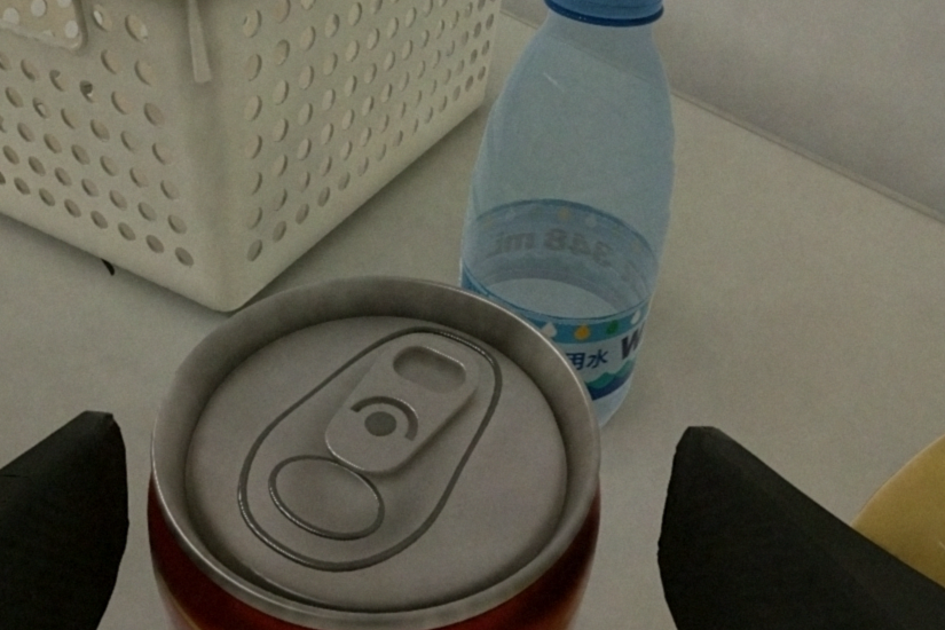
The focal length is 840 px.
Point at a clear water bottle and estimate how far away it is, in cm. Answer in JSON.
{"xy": [577, 164], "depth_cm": 23.0}
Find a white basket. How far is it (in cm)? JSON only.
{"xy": [241, 162], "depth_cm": 29.7}
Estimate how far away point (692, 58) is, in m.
0.513
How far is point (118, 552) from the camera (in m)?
0.113
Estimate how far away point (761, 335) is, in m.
0.345
